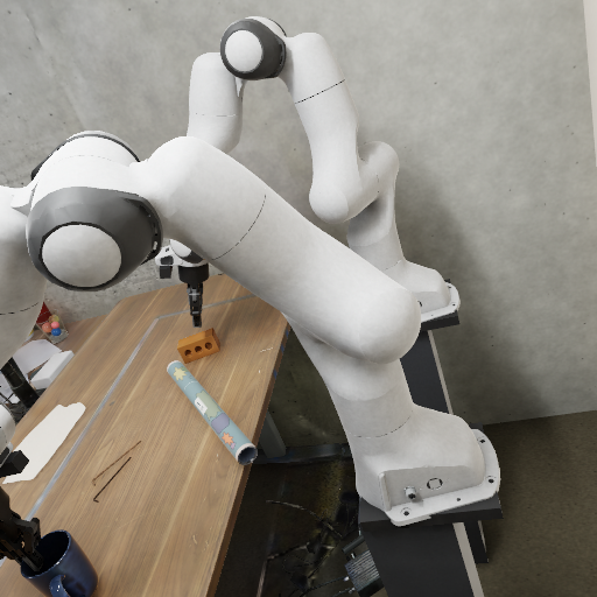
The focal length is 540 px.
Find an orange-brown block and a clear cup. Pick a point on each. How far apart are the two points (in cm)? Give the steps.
Orange-brown block: at (191, 353), depth ≈ 143.5 cm
Clear cup: at (57, 335), depth ≈ 197.3 cm
Difference across the image ≈ 59.5 cm
Depth difference = 197.3 − 143.5 = 53.8 cm
Total distance = √(difference across the image² + depth difference²) = √(59.5² + 53.8²) = 80.2 cm
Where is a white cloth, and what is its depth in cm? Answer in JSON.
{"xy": [43, 440], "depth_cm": 133.3}
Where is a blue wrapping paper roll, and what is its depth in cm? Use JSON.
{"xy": [180, 377], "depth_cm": 131.0}
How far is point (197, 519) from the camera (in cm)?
94.9
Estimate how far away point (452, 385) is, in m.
2.002
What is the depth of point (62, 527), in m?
1.045
